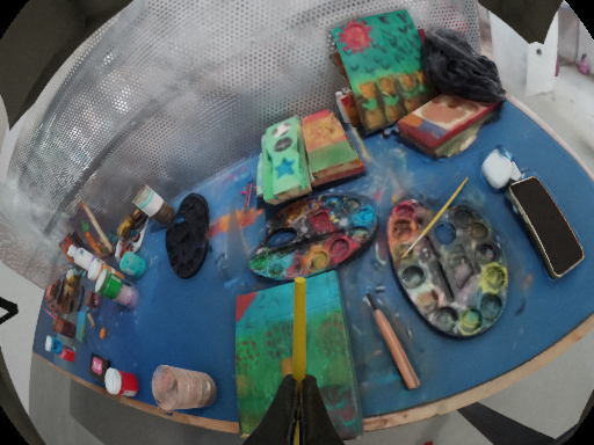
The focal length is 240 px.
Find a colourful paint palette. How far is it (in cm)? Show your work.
Position in the image: (318, 247)
Edges: (249, 261), (374, 211)
Apparent size = √((374 − 249)² + (261 − 211)²) = 135 px
Actual size ≈ 21.7 cm
Distance from the camera = focal length × actual size ÷ apparent size = 240 × 21.7 ÷ 135 = 38.6 cm
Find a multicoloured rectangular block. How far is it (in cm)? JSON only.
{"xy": [321, 135], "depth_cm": 45.0}
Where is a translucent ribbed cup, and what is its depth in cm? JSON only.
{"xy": [186, 394], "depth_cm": 23.7}
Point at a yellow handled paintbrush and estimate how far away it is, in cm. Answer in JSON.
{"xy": [299, 294], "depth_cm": 6.6}
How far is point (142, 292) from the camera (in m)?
0.501
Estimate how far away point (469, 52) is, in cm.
28.9
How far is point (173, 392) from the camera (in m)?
0.271
